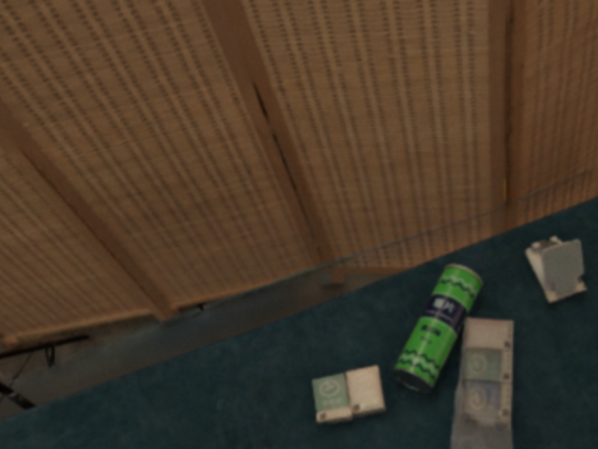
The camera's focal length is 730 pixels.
Prompt: What's the actual width across the green chips can at pixel (434, 340) in mm? Use a full sentence.
Response: The true width of the green chips can at pixel (434, 340) is 66 millimetres.

Prompt: Guess the length of the green chips can at pixel (434, 340). (Unit: mm) Use a full sentence.
Response: Physically, the green chips can at pixel (434, 340) is about 202 millimetres in length.

Prompt: If you stretched a string from the clear plastic pack at pixel (480, 358) straight to the green chips can at pixel (434, 340), how long would it be in mm? Use a full sentence.
Response: The estimated distance from the green chips can at pixel (434, 340) to the clear plastic pack at pixel (480, 358) is 75 millimetres.

Prompt: How much distance separates the camera from the clear plastic pack at pixel (480, 358) in mm? Use a full sentence.
Response: The depth of the clear plastic pack at pixel (480, 358) is 1122 millimetres.

Prompt: Compute the depth of the green chips can at pixel (434, 340) in camera coordinates. (Unit: mm) Use a full sentence.
Response: From the viewpoint of this photo, the green chips can at pixel (434, 340) is 1120 millimetres away.

